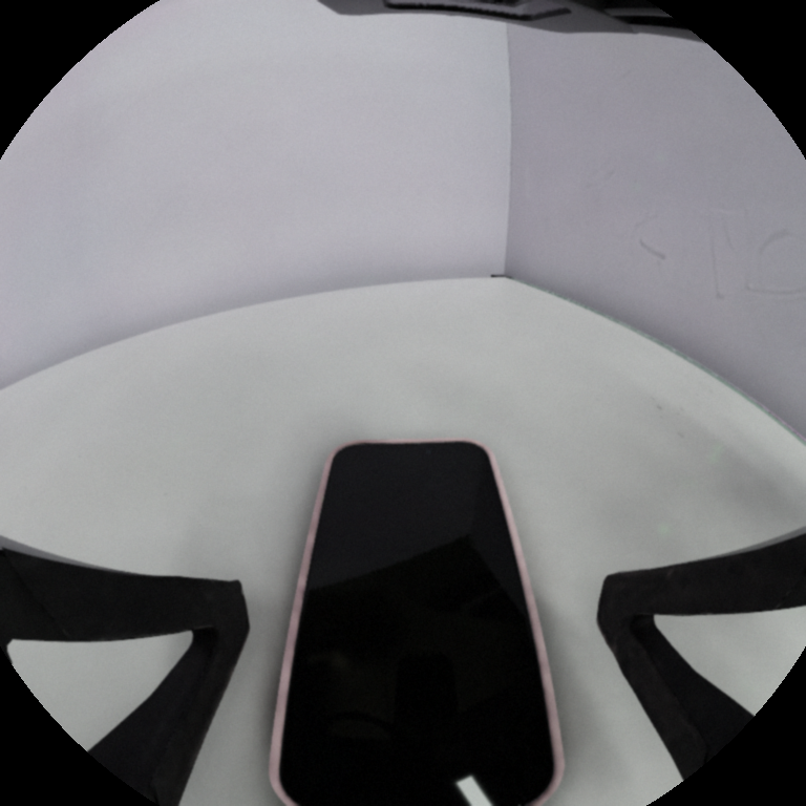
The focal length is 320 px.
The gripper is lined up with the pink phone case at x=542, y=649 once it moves 1.3 inches right and 0.7 inches down.
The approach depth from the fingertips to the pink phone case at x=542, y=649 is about 0.4 inches.
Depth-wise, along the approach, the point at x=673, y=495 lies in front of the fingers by 2.5 inches.
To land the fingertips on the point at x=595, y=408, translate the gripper 4.9 inches right, 2.5 inches up and 4.9 inches forward.
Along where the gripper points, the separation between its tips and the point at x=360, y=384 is 5.9 inches.
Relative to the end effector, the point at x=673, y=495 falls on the right.
